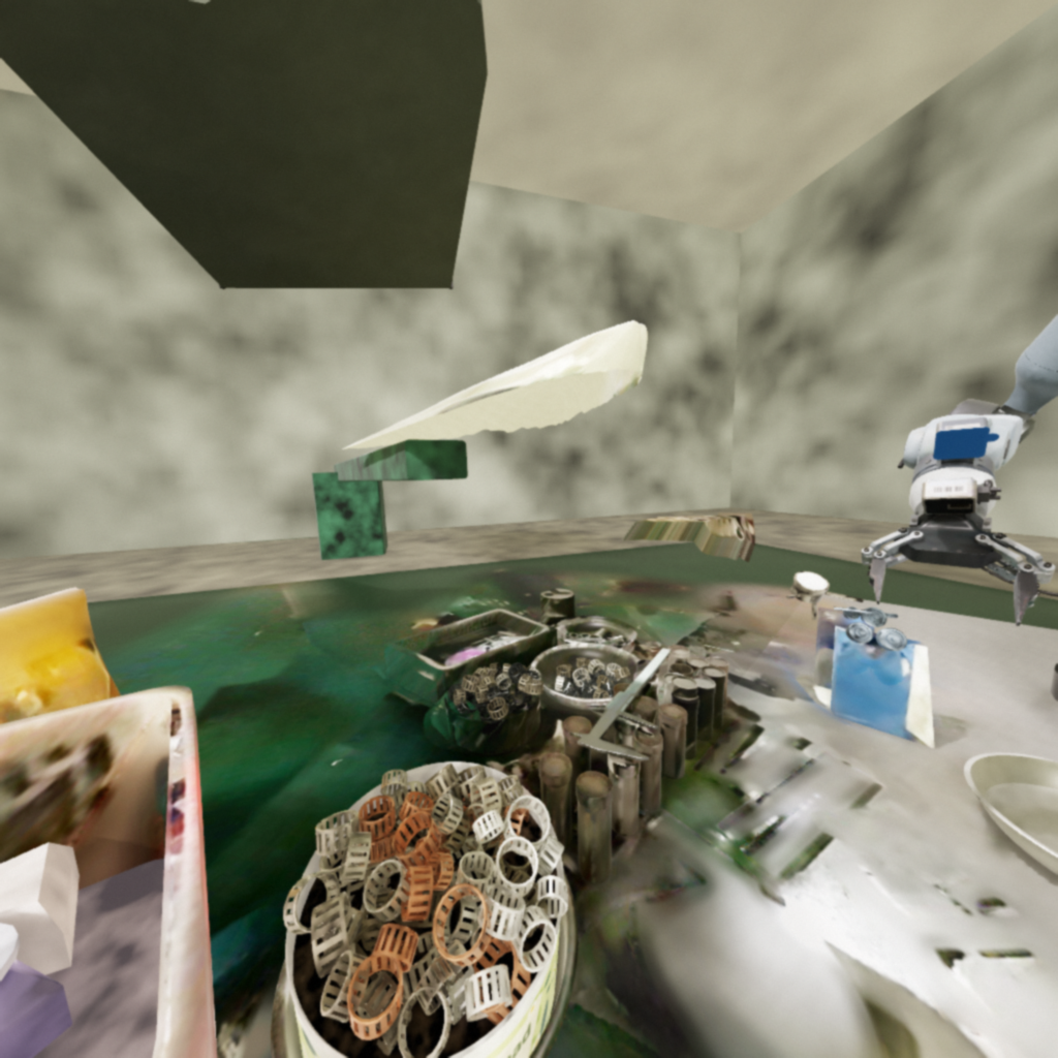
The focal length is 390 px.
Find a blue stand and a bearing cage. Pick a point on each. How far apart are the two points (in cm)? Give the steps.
Blue stand: at (865, 691), depth ~ 66.6 cm
Bearing cage: at (375, 876), depth ~ 28.3 cm
Gap across the image ~ 69.4 cm
Depth gap = 66.6 - 28.3 = 38.3 cm
Total distance = sqrt(gap across the image**2 + depth gap**2) = sqrt(69.4**2 + 38.3**2) = 79.3 cm
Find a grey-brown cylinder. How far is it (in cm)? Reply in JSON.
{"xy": [597, 806], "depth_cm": 40.7}
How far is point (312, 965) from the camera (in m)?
0.264
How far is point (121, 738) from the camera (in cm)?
24.8
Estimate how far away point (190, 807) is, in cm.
16.5
